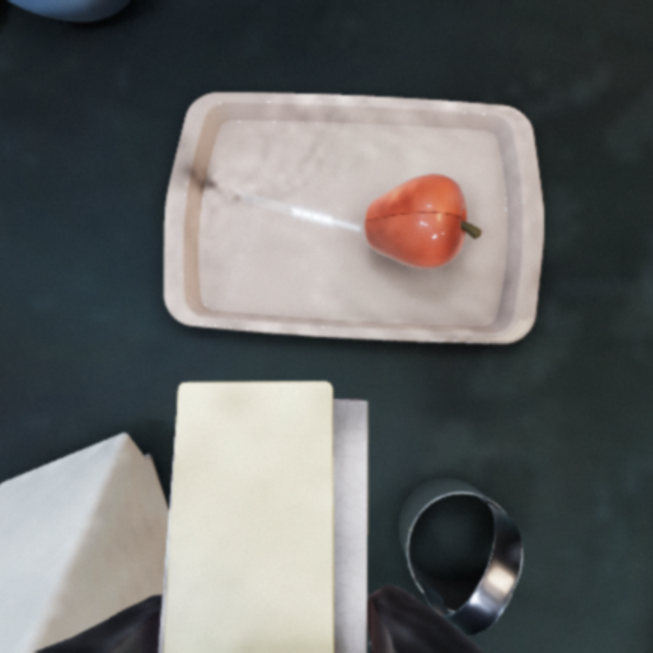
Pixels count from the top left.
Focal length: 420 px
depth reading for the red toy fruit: 8.2 inches
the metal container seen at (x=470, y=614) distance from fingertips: 4.6 inches
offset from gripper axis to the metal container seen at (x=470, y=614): right: 2.6 inches, down: 2.6 inches
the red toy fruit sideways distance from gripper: right: 2.1 inches
